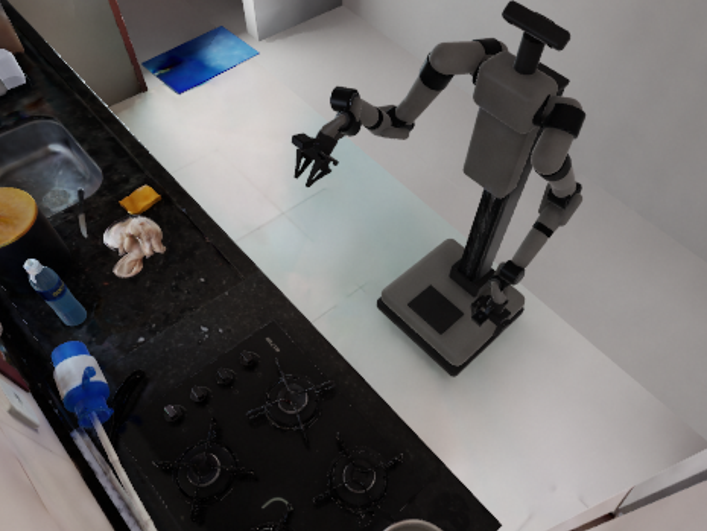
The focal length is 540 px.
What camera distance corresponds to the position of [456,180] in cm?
298.2

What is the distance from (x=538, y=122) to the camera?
1.390 m

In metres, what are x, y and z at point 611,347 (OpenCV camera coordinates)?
(1.186, 0.378, 2.402)

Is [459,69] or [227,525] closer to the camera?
[227,525]

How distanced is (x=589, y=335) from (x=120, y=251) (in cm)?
199.3

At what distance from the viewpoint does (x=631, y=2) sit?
7.711ft

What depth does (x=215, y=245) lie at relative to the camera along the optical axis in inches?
61.52

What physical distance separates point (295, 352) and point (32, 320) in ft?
2.284

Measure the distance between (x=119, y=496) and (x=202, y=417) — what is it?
0.232 metres

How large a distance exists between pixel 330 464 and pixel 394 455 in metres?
0.148

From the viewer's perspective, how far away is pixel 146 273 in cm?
152.9

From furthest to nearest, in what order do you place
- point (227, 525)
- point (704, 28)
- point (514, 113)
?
point (704, 28) > point (514, 113) > point (227, 525)

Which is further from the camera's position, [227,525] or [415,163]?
[415,163]

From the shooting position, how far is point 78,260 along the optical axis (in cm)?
154.8

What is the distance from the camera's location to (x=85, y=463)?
111.0cm

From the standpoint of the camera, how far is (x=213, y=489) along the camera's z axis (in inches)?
45.68

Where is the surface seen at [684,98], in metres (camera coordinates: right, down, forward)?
(1.476, -0.741, 2.372)
